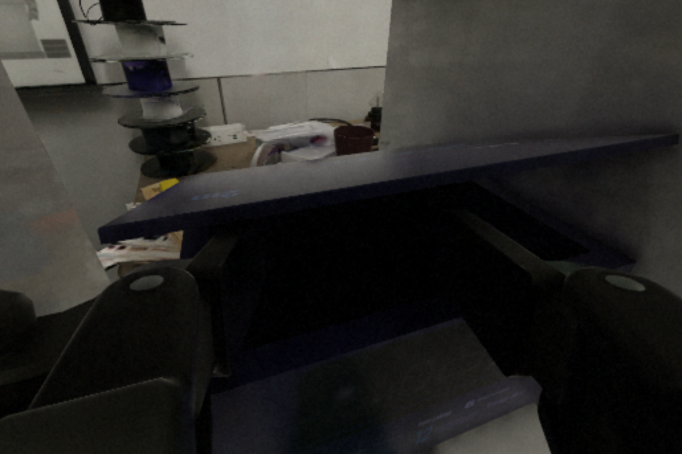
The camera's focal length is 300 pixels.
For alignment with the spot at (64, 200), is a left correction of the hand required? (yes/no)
Yes
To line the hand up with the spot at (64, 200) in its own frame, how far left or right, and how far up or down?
21.6 cm to the left and 3.0 cm down
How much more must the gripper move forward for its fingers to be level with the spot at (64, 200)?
15.0 cm
